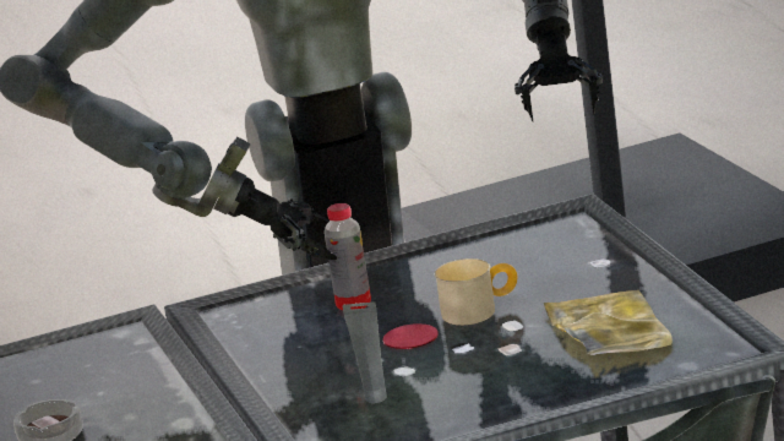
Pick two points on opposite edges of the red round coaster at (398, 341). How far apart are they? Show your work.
Actual span ≈ 9.0 cm
Edge pixels: (383, 340), (438, 333)
Span in the image = √((438 − 383)² + (340 − 333)²) = 55 px
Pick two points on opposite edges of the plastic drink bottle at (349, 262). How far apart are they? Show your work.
Actual span ≈ 5.9 cm
Edge pixels: (329, 266), (364, 260)
Span in the image = √((364 − 329)² + (266 − 260)²) = 36 px
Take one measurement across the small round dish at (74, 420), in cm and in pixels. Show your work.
Actual span ≈ 10.7 cm
Edge pixels: (13, 420), (82, 420)
Span in the image = 82 − 13 = 69 px
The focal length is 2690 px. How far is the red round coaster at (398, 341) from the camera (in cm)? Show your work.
Depth = focal length × actual span ÷ span in the image = 2690 × 9.0 ÷ 55 = 440.2 cm
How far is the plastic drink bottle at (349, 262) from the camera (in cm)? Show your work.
Depth = focal length × actual span ÷ span in the image = 2690 × 5.9 ÷ 36 = 440.9 cm
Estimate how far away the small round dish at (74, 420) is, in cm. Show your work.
Depth = focal length × actual span ÷ span in the image = 2690 × 10.7 ÷ 69 = 417.1 cm
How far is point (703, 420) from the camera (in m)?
3.769
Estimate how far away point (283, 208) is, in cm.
449.5
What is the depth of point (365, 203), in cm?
475.0
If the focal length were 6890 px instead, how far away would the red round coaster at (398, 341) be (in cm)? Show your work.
Depth = focal length × actual span ÷ span in the image = 6890 × 9.0 ÷ 55 = 1127.5 cm
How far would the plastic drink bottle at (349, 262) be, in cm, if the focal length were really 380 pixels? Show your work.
Depth = focal length × actual span ÷ span in the image = 380 × 5.9 ÷ 36 = 62.3 cm
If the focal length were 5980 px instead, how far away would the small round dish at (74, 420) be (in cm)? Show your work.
Depth = focal length × actual span ÷ span in the image = 5980 × 10.7 ÷ 69 = 927.3 cm
